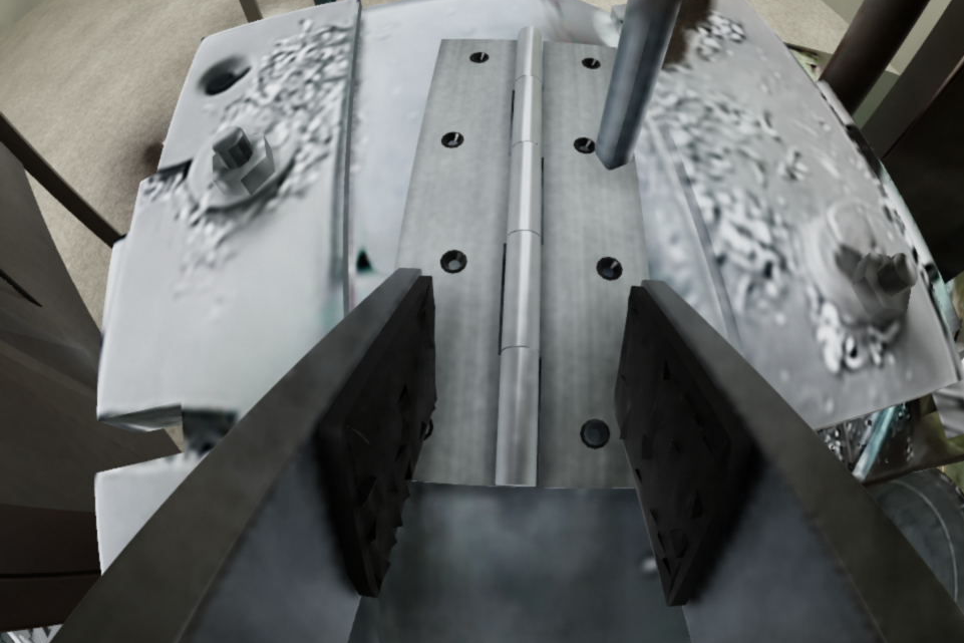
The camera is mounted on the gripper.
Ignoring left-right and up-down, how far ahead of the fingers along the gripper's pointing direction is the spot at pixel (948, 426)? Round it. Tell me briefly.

About 0.01 metres along the axis.

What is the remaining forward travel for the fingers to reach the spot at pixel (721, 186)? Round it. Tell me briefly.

Roughly 0.04 metres ahead of the tips.

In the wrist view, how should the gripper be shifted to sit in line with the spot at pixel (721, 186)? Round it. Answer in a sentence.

Shift 0.05 metres to the right and 0.02 metres up.

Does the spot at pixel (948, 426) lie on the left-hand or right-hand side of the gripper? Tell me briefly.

Right, I think.

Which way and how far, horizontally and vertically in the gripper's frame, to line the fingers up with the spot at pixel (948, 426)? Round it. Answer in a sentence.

The sideways and vertical offset from the gripper's axis to the spot at pixel (948, 426) is 0.13 metres to the right and 0.03 metres down.

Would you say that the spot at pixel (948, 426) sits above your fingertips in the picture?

No.

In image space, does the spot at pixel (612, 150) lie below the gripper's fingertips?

No.

